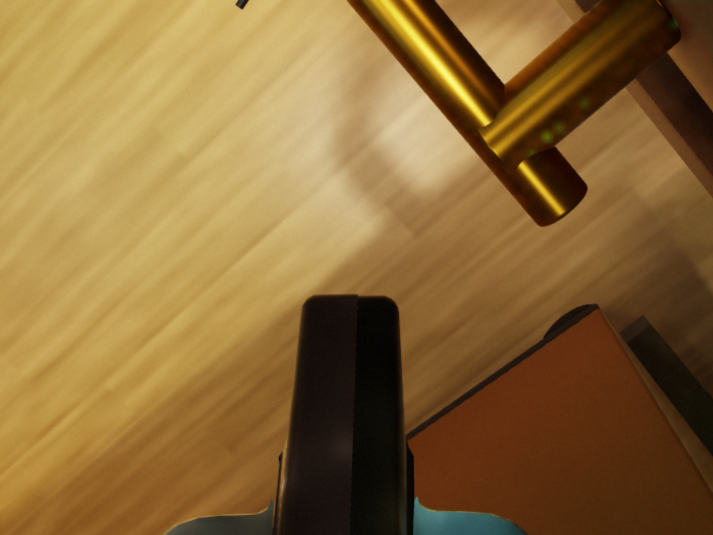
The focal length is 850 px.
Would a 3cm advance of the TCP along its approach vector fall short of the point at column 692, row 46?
Yes.
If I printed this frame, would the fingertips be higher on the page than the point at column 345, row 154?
No.
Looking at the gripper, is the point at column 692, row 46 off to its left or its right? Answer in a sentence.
I'd say right.
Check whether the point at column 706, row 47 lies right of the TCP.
Yes.
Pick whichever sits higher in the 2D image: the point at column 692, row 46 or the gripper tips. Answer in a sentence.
The point at column 692, row 46 is higher in the 2D image.
